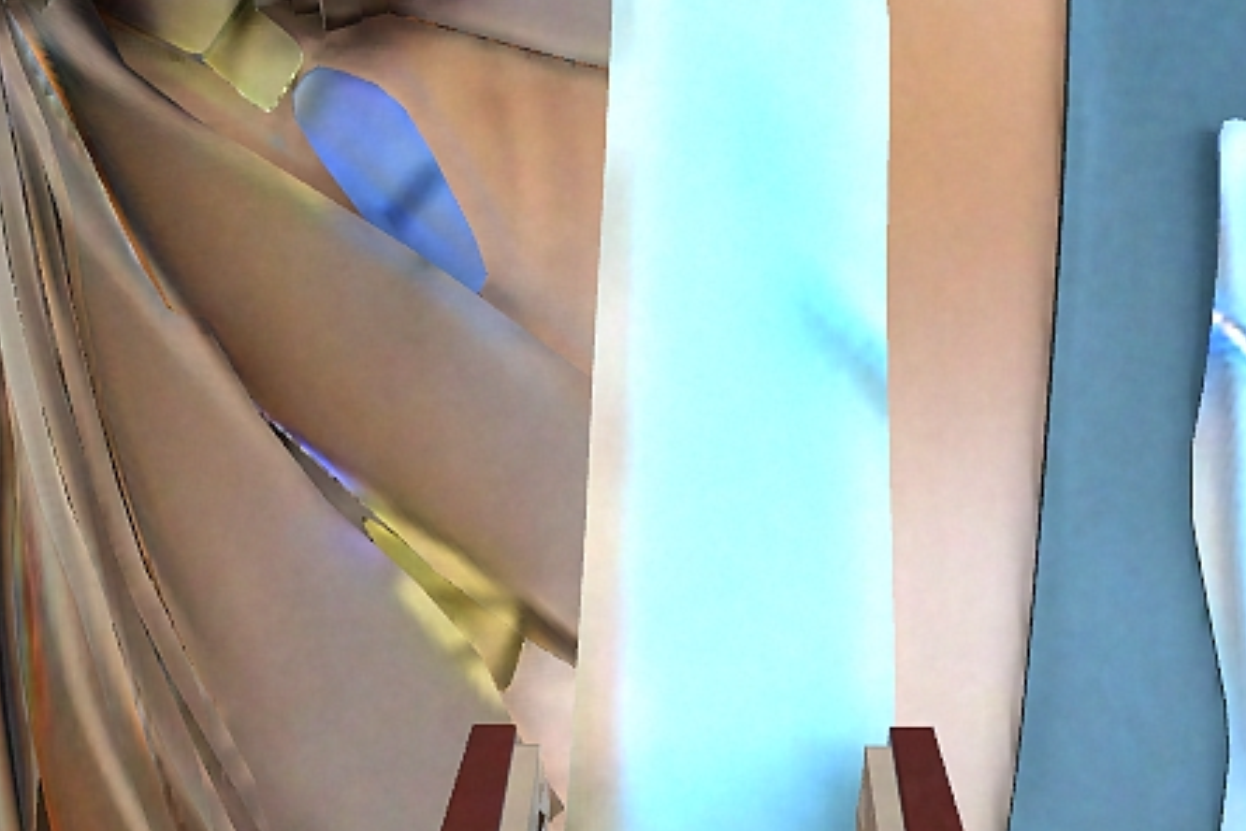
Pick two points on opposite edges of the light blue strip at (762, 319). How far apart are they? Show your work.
Real size ≈ 2.7 cm
Endpoints: (598, 310), (886, 326)
Apparent size = √((886 - 598)² + (326 - 310)²) = 288 px
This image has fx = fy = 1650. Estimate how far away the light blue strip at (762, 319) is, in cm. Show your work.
Distance = focal length × real size / apparent size = 1650 × 2.7 / 288 = 15.5 cm
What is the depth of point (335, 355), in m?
0.245
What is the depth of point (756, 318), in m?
0.155
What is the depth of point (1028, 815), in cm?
23.4
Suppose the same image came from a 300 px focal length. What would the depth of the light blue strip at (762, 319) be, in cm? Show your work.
Distance = focal length × real size / apparent size = 300 × 2.7 / 288 = 2.8 cm
